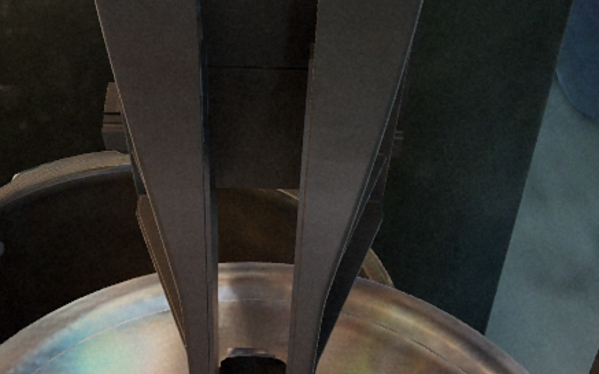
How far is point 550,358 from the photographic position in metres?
1.696

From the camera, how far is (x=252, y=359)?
0.750 ft

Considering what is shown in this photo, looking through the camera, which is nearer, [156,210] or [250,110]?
[156,210]

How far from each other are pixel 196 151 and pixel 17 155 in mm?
549

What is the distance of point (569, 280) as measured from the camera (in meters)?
1.836

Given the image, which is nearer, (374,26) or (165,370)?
(374,26)

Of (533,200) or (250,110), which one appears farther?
(533,200)

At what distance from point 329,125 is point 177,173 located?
3.3 centimetres

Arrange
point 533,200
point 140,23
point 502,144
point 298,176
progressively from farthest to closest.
point 533,200 → point 502,144 → point 298,176 → point 140,23

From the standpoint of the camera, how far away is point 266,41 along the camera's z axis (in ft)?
0.708

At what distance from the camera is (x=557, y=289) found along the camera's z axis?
1816mm

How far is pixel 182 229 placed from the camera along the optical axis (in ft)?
0.666

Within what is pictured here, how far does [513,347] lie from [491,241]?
967 millimetres

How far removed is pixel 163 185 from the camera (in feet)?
0.661

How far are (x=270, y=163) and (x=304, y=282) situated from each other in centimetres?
5.7

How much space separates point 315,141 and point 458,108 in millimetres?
517

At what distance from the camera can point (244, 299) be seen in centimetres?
28.7

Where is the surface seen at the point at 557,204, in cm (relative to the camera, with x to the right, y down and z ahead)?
(52.5, 3.6, 199.0)

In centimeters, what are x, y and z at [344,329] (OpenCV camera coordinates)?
(1.3, 4.1, 28.2)

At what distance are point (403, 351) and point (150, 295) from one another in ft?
0.246

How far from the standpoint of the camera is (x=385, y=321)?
0.924 ft

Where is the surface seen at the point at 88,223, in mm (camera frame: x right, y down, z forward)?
(-103, 18, 469)

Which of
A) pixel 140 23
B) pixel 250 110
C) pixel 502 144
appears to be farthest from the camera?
pixel 502 144
